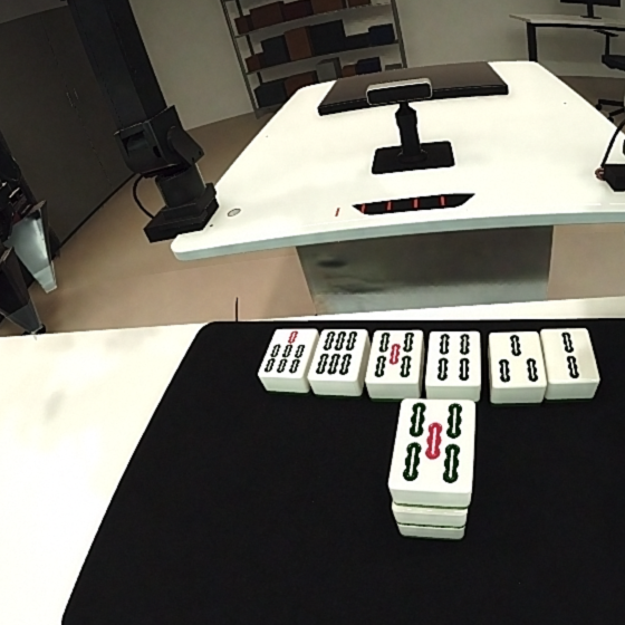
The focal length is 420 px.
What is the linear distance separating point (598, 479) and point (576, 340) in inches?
3.44

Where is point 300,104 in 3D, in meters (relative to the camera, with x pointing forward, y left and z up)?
(0.903, 0.036, 0.492)

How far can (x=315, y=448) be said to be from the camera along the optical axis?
0.25m

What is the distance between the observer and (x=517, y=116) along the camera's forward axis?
1.870ft

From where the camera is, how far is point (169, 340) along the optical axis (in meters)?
0.37

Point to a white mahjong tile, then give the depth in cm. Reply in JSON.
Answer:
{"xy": [400, 354], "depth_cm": 25.4}

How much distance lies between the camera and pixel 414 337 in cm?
26.1

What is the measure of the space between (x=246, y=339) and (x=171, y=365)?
0.239 feet

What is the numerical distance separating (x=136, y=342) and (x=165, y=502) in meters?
0.19

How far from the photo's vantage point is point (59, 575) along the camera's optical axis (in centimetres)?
21.6

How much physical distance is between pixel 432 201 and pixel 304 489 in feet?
1.10

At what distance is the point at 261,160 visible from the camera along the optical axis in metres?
0.67

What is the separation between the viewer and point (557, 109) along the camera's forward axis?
56.6 centimetres

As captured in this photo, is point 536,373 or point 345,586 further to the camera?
point 536,373

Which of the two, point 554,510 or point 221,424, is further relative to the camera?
point 221,424

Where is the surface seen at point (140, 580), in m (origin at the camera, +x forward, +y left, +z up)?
(0.202, 0.109, -0.161)

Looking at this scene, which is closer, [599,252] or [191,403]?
[191,403]

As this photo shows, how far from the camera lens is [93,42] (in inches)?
14.21
